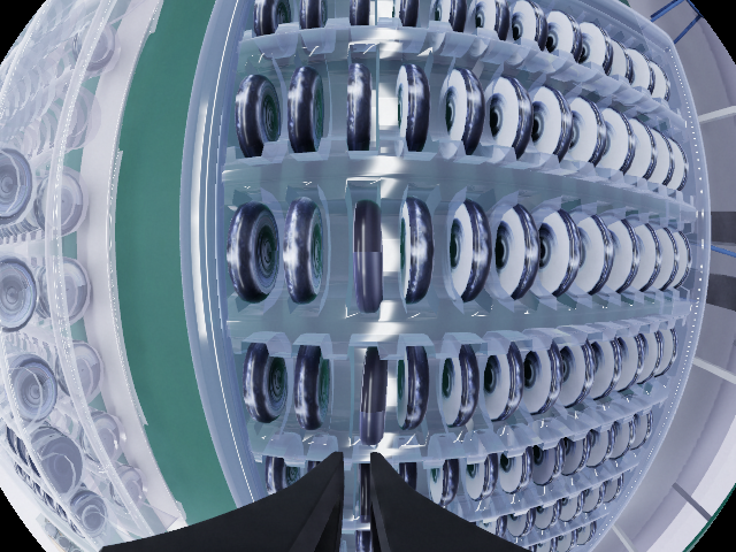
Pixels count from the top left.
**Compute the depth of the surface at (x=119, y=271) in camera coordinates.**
Roughly 13.2 centimeters from the viewpoint.

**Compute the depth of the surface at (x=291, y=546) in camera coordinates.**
Roughly 2.5 centimeters from the viewpoint.

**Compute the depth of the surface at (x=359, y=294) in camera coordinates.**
Roughly 8.7 centimeters from the viewpoint.

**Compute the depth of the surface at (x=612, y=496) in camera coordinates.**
Roughly 11.0 centimeters from the viewpoint.

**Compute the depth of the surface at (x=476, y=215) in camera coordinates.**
Roughly 8.9 centimeters from the viewpoint.

